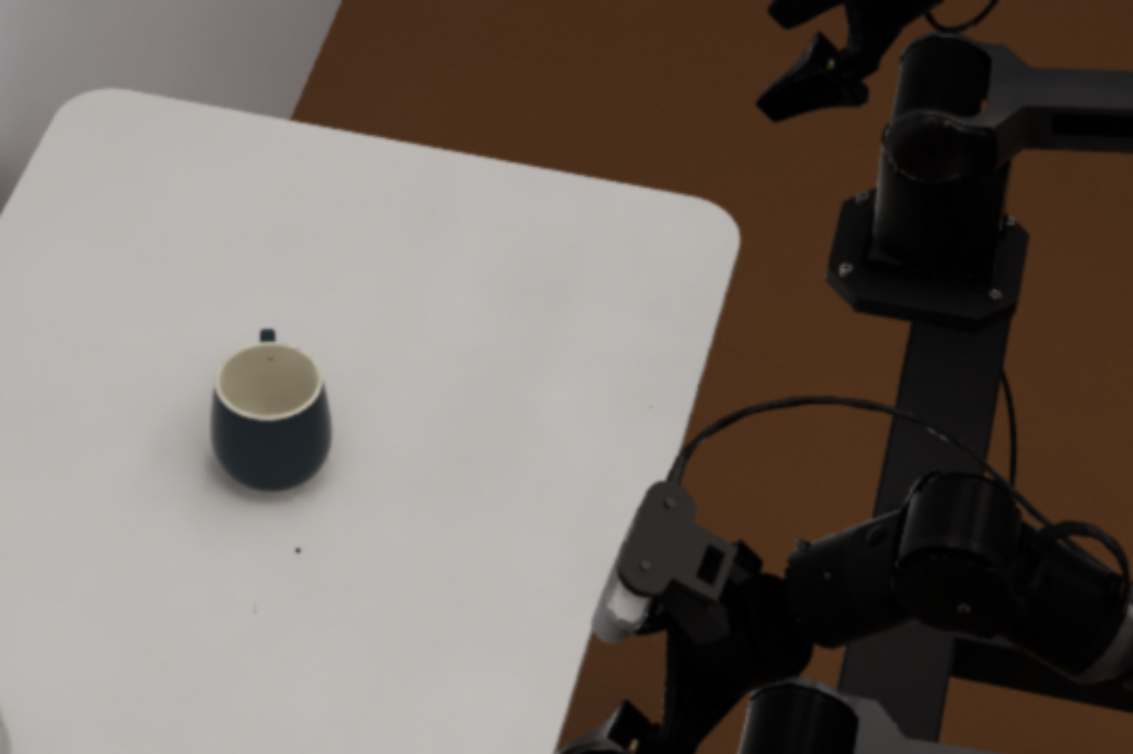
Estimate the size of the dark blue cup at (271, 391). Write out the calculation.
Actual size: about 12.8 cm
Edges: (271, 329), (271, 491)
Apparent size = 491 - 329 = 162 px
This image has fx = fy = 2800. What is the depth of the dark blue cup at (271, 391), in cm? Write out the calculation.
Distance = focal length * actual size / apparent size = 2800 * 12.8 / 162 = 221.2 cm
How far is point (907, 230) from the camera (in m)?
1.99
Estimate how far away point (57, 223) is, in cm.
232.4
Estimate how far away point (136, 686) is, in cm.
201.6
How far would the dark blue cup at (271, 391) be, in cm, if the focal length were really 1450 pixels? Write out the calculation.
Distance = focal length * actual size / apparent size = 1450 * 12.8 / 162 = 114.6 cm
